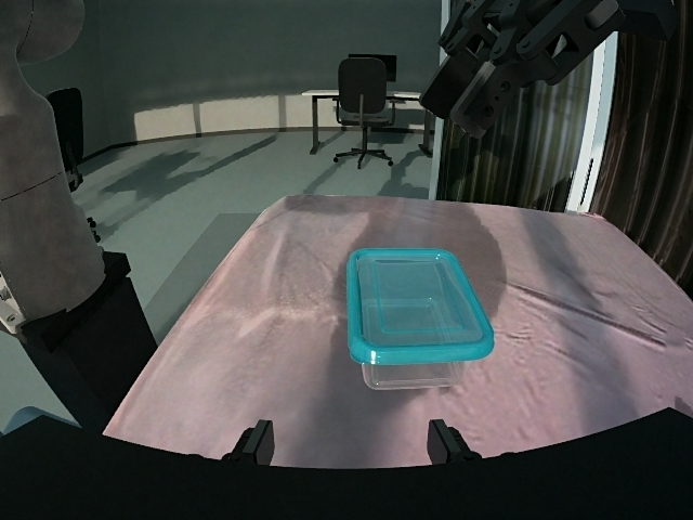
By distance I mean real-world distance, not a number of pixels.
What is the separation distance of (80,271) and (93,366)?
0.379ft

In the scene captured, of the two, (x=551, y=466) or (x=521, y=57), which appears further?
(x=521, y=57)

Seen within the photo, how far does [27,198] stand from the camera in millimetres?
234

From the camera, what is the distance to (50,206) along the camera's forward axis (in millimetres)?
261

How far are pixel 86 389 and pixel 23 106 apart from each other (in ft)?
1.071

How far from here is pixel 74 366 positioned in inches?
11.42

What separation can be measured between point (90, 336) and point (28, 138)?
232 mm

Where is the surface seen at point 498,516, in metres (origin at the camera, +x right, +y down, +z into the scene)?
(0.013, 0.022, 0.021)

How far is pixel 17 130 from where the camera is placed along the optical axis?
0.203 m

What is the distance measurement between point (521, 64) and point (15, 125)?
0.405 m

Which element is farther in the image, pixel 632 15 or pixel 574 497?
pixel 632 15

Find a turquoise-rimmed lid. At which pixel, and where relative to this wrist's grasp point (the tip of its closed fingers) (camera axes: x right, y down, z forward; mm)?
[450, 321], offset (76, -50, 70)

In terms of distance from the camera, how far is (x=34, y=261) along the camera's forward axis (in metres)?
0.255

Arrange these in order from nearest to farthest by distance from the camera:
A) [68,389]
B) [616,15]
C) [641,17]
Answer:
[616,15], [641,17], [68,389]

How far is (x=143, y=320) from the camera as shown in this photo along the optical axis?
0.423m

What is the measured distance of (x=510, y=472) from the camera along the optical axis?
0.090 feet

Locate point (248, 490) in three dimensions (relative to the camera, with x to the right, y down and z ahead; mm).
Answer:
(-9, 22, 26)

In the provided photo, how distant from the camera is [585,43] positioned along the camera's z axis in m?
0.107
